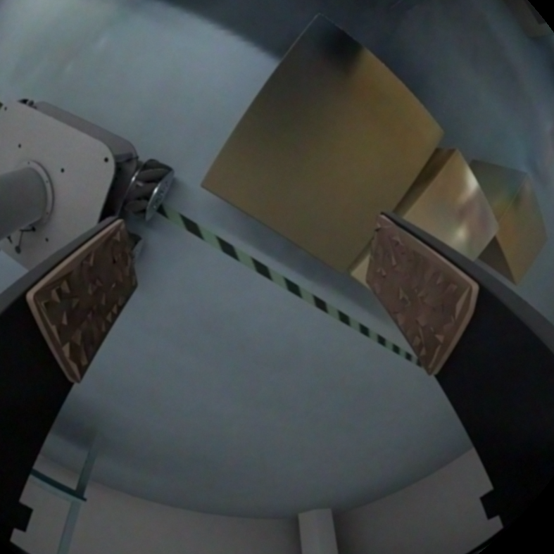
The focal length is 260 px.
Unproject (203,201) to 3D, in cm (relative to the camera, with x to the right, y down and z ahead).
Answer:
(-24.5, -25.3, 82.8)

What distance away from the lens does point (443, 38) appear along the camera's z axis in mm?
572

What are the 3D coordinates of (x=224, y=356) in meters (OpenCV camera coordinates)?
(-0.245, 0.385, 1.196)

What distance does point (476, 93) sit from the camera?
2.265ft

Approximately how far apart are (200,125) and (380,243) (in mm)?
823

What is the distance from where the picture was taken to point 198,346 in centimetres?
115.0

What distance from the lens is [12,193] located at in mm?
333

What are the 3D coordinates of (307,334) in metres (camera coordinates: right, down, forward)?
(0.144, 0.264, 1.175)

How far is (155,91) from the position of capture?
61.8 cm

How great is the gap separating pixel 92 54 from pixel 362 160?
0.96 m

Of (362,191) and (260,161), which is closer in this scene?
(260,161)

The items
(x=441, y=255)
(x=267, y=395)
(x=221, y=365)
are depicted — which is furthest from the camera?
(x=267, y=395)

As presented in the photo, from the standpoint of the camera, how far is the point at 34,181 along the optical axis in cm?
40.5

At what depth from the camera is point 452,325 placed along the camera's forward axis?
46 mm

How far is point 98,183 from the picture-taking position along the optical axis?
483 mm

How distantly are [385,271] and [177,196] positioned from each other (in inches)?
33.98

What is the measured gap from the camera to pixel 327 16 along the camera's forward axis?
543 millimetres

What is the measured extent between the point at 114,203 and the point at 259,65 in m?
0.62

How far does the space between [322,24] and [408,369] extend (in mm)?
1719

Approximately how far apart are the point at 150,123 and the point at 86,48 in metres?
0.43

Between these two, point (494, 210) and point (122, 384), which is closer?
point (494, 210)

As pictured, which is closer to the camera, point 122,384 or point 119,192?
point 119,192

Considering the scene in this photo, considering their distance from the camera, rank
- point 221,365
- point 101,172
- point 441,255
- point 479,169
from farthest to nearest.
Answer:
point 221,365
point 479,169
point 101,172
point 441,255
